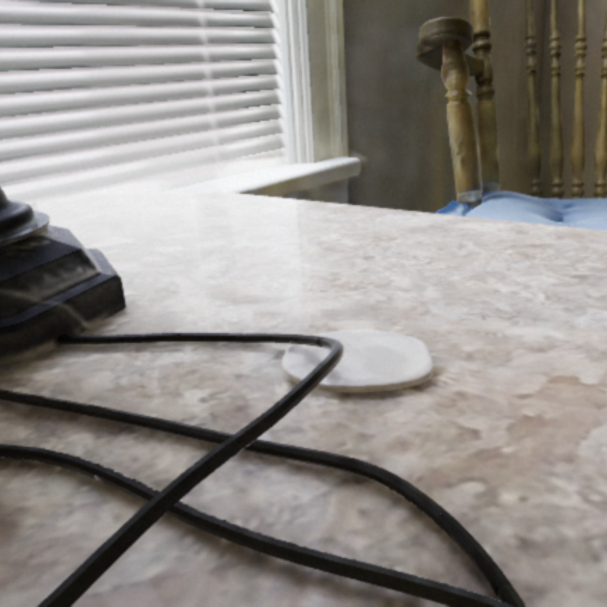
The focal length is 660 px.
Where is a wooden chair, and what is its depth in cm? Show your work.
Pixel: (450, 44)
Opposite edges: (451, 16), (465, 203)
Apparent span = √((465 − 451)² + (203 − 16)²) = 188 px
Physical span ≈ 23.7 cm
Distance = focal length × physical span ÷ apparent span = 660 × 23.7 ÷ 188 = 83.2 cm
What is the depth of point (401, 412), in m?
0.188
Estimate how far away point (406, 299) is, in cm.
27.7
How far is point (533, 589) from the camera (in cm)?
12.4
